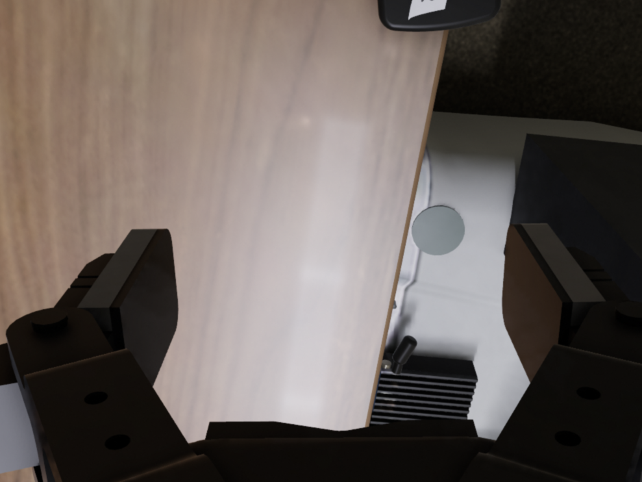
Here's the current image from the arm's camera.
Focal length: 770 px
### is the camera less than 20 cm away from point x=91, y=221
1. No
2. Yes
1.

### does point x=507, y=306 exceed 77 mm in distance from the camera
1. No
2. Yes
2.

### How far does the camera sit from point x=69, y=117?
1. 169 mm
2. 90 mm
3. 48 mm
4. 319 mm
4.

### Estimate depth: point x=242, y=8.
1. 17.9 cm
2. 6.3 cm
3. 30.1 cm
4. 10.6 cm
3.

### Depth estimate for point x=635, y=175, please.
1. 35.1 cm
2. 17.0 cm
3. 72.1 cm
3.

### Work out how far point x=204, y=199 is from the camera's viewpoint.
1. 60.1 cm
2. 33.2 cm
2.

